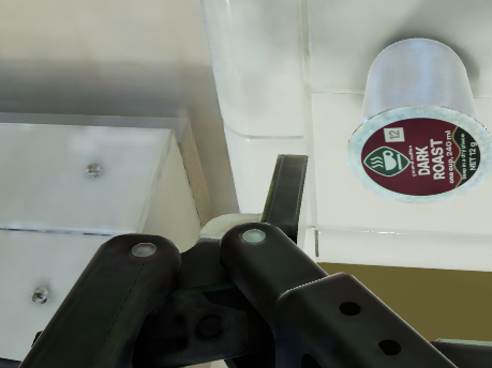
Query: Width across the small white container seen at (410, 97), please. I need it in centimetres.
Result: 4.7
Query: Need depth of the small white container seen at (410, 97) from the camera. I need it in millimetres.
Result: 214
